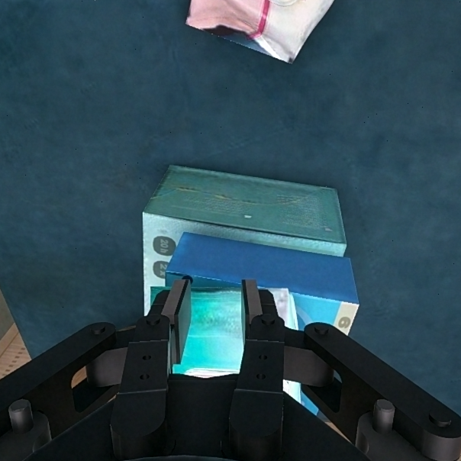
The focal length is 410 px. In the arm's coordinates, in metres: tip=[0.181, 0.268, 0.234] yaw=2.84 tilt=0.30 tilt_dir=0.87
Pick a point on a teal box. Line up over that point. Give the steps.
Teal box: at (228, 205)
Going straight down, the gripper lands at: (253, 136)
Error right in the picture ≈ -0.015 m
Error up in the picture ≈ -0.038 m
Picture right, in the arm's axes = (cos(yaw), sin(yaw)) = (cos(2.84), sin(2.84)) = (-0.955, 0.297)
Picture up, in the arm's axes = (-sin(yaw), cos(yaw)) = (-0.297, -0.955)
Move = error right · picture right + error up · picture up = -0.015 · (-0.955, 0.297) + (-0.038) · (-0.297, -0.955) = (0.026, 0.032) m
Goal = tip + move = (0.181, 0.268) + (0.026, 0.032) = (0.207, 0.300) m
Length of the move = √(0.026² + 0.032²) = 0.041 m
Lined up to begin with (within 0.02 m)? 0.041 ≥ 0.02, so no
